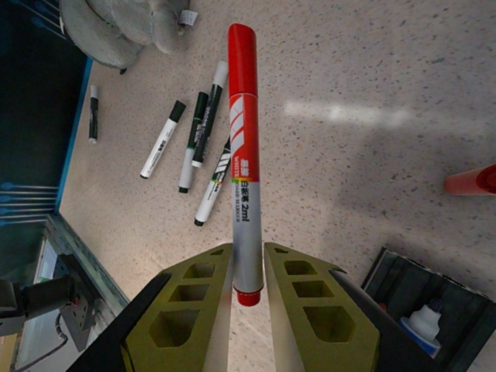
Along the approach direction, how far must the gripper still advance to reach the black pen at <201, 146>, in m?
0.159

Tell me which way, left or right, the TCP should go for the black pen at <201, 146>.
left

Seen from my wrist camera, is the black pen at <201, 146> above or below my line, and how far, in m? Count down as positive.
-0.023

